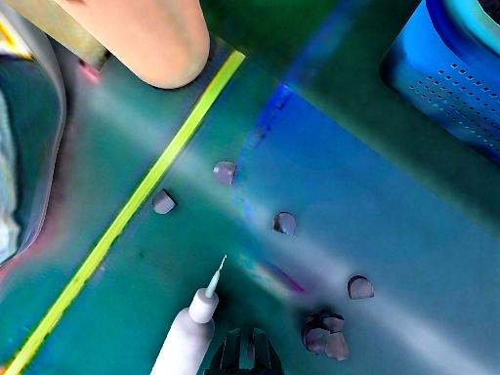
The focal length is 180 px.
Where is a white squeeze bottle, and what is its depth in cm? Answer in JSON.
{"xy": [186, 338], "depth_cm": 12.2}
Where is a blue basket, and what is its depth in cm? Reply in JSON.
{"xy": [434, 44], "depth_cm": 9.9}
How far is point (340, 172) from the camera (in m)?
0.15
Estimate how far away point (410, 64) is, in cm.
11.9
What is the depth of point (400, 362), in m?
0.15
